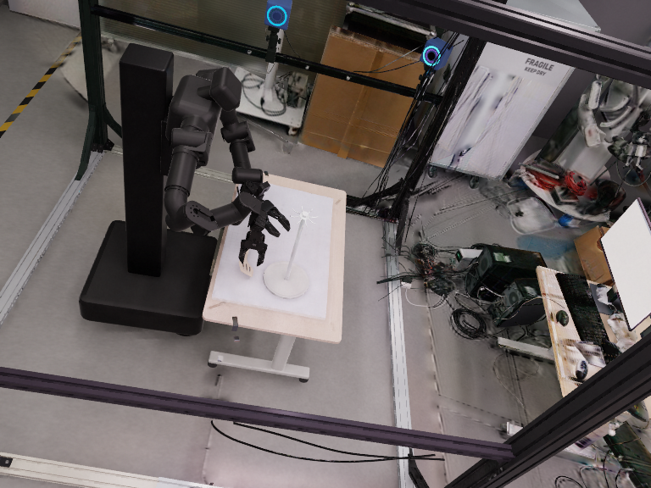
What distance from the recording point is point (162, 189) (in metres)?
2.255

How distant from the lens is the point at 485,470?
1.792 m

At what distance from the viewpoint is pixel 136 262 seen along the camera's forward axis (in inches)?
102.21

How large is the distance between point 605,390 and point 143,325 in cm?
207.2

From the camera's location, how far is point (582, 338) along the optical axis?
257.9 cm

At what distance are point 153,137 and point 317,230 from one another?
938 millimetres

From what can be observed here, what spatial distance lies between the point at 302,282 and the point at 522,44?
5.820 ft

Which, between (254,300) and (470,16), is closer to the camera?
(470,16)

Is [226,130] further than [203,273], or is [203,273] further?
[203,273]

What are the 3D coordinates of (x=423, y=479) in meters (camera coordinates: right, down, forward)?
(0.450, 1.085, 2.412)

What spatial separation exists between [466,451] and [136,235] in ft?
5.595

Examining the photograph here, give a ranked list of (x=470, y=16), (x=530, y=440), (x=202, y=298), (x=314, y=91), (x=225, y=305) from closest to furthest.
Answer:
(x=470, y=16) → (x=530, y=440) → (x=225, y=305) → (x=202, y=298) → (x=314, y=91)

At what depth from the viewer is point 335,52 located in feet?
12.137

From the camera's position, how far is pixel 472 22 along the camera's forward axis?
2.304 ft

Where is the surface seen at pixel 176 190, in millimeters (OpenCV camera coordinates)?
(-494, -179, 1743)

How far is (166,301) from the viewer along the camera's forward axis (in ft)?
8.527

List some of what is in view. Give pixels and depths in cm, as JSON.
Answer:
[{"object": "white utensil stand", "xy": [285, 273], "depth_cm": 239.5}]

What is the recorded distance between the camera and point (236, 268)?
7.741 feet
